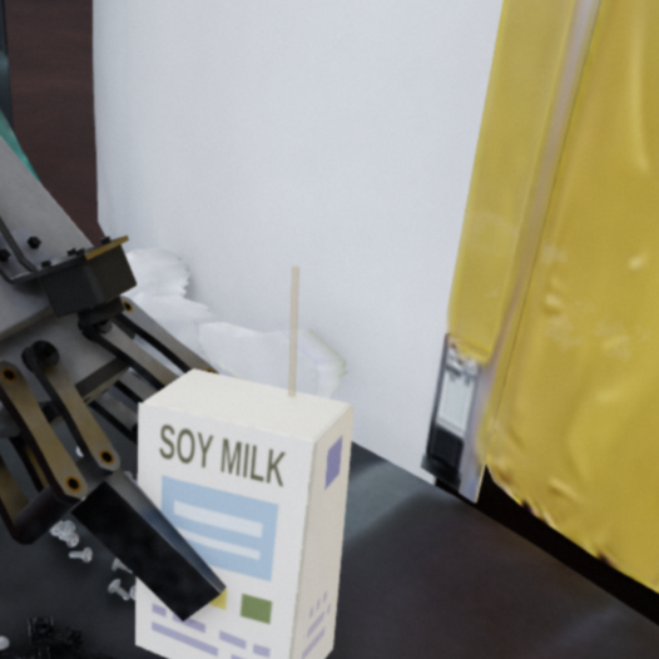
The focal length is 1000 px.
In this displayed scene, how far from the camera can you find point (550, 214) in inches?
20.29

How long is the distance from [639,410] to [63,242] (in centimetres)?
29.5

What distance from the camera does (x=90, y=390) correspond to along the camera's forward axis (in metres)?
0.361

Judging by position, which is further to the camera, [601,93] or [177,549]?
[601,93]

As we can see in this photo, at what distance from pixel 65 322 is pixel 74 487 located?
7.6cm

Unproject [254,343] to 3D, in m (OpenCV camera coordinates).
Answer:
(-0.048, 0.009, 0.637)

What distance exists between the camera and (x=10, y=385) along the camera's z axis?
330mm

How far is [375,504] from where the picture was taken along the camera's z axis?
53.9 centimetres

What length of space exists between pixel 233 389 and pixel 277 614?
81mm

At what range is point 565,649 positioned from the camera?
0.456 m

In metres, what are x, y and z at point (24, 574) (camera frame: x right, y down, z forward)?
(-0.144, 0.115, 0.461)

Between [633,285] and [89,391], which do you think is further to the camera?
[633,285]

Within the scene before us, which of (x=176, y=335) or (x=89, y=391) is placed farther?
(x=176, y=335)

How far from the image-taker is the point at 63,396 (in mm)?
343

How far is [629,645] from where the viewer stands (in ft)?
1.517

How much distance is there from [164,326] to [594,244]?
293 mm

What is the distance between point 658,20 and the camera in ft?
1.479
